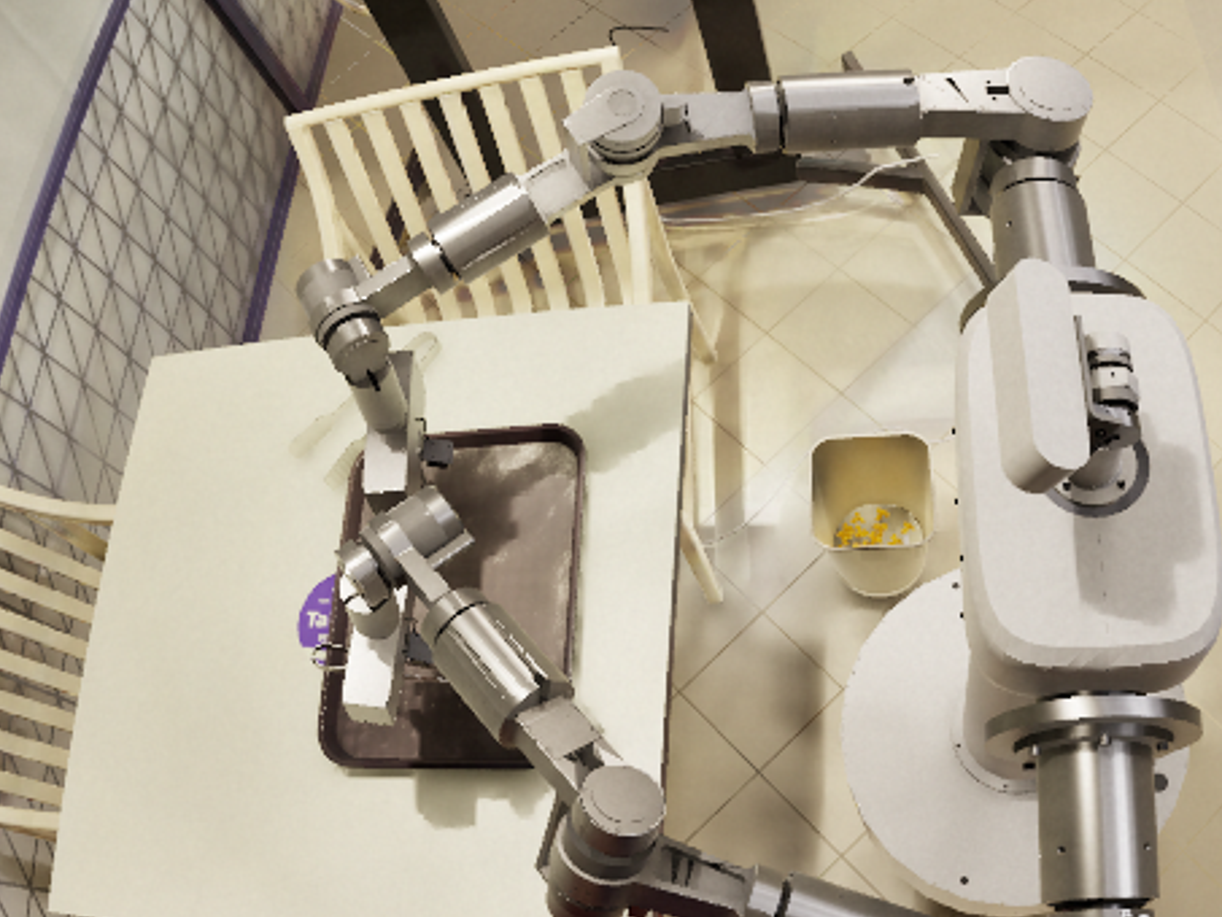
Estimate the beige bin seen at (905, 454)'s real width, not how big it looks in the image. (in feet)

0.7

Give me the depth of the cream slatted chair seen at (511, 149). (in feet)

5.5

Let me check the distance from the beige bin seen at (905, 454) to the cream slatted chair seen at (511, 149). (in feet)

2.6

How far is the beige bin seen at (905, 454) from me, looking through this camera (feet)?

6.3

